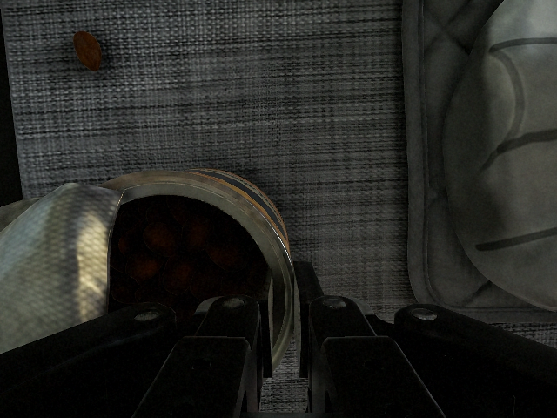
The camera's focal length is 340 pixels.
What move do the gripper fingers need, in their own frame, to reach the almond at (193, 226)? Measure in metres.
left: 0.034 m / up: 0.020 m / forward: 0.011 m
